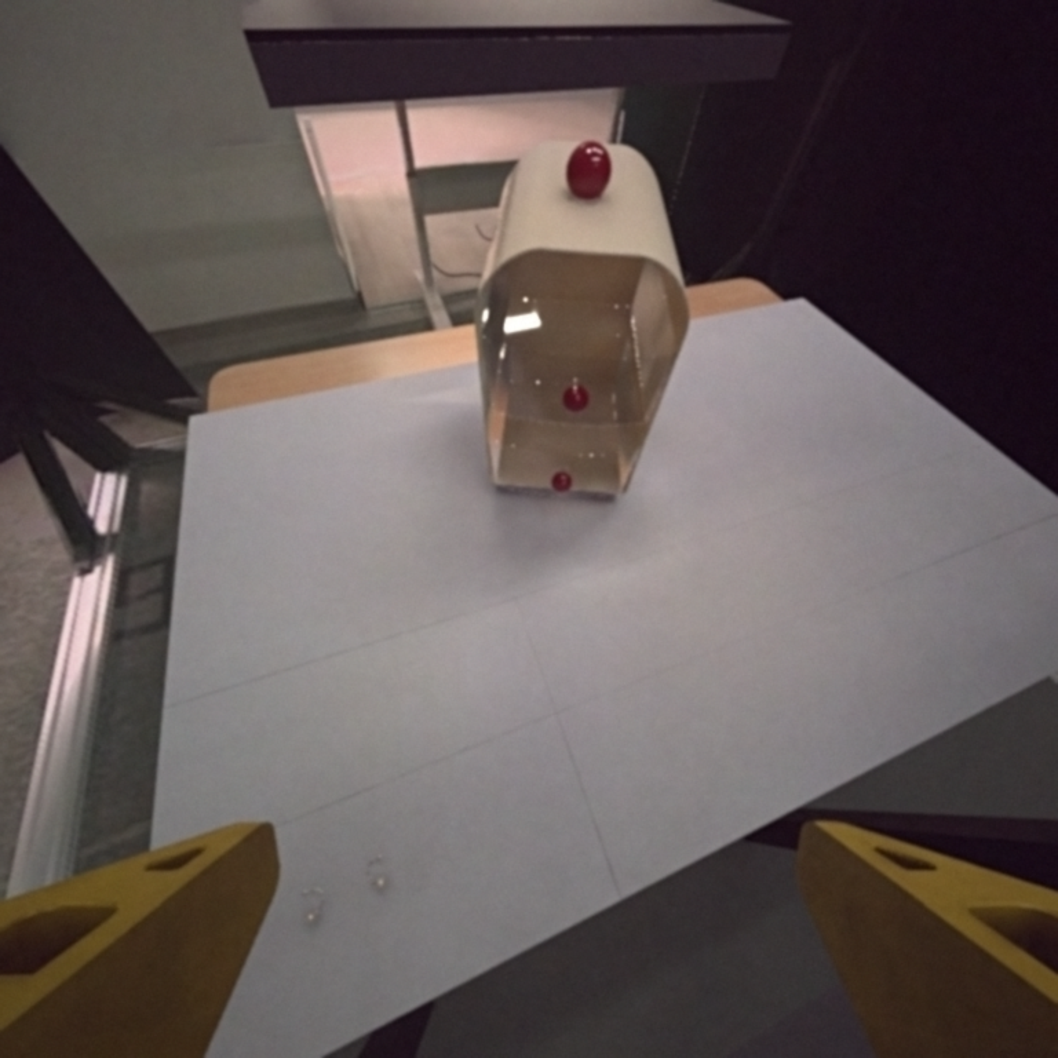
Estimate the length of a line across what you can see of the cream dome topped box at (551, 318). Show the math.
Real span: about 12.8 cm
Edges: (473, 318), (690, 318)
Span in the image = 690 - 473 = 217 px
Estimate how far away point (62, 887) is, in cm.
5.4
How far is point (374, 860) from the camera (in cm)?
23.9
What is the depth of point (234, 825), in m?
0.069
